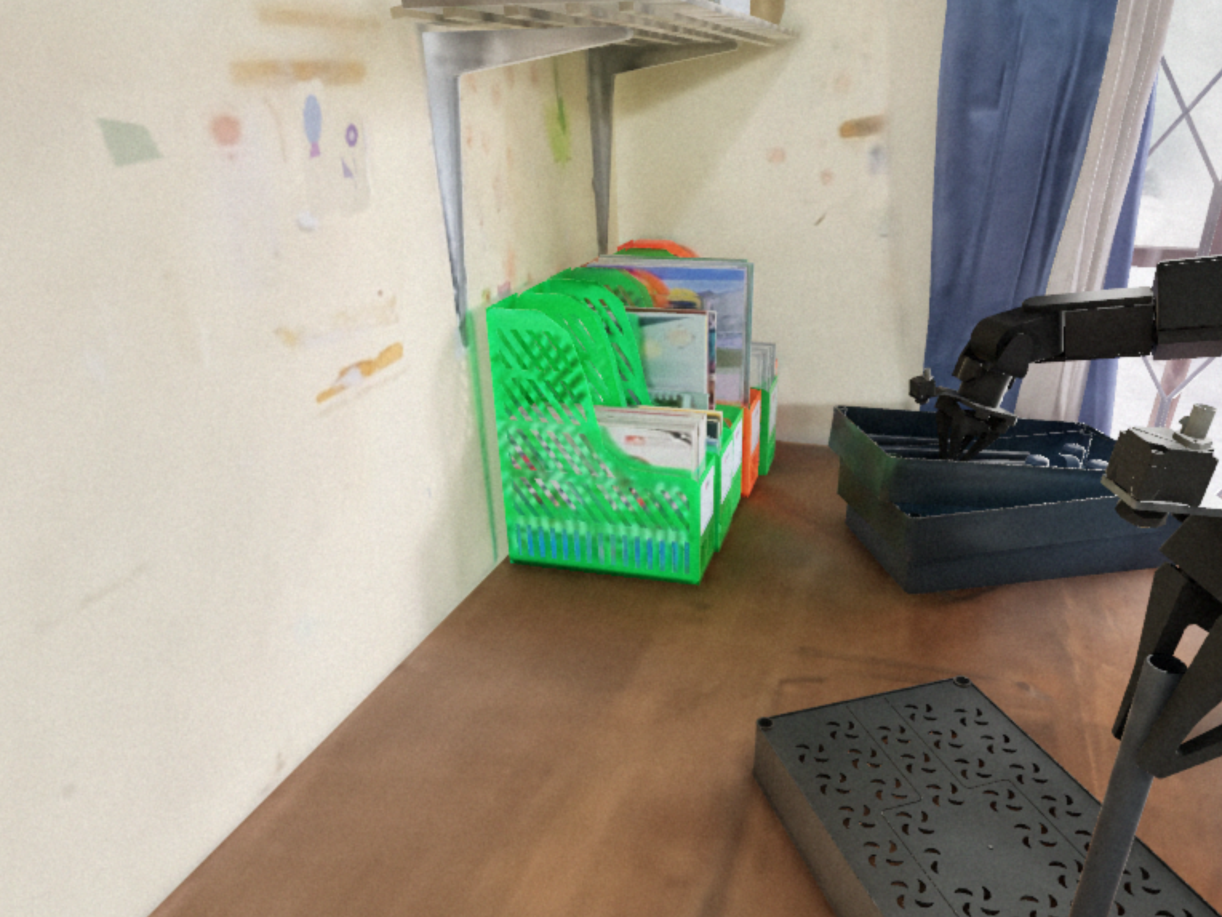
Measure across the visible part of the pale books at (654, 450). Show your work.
Physical size ≈ 11.3 cm
Edges: (604, 447), (694, 454)
Size in the image = √((694 - 604)² + (454 - 447)²) = 90 px
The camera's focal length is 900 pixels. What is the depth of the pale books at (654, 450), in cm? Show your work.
Depth = focal length × physical size / size in the image = 900 × 11.3 / 90 = 113.0 cm
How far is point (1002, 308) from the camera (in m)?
1.392
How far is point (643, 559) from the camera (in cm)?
115.9
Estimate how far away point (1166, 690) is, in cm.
36.3
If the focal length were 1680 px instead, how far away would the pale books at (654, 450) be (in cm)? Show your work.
Depth = focal length × physical size / size in the image = 1680 × 11.3 / 90 = 210.9 cm
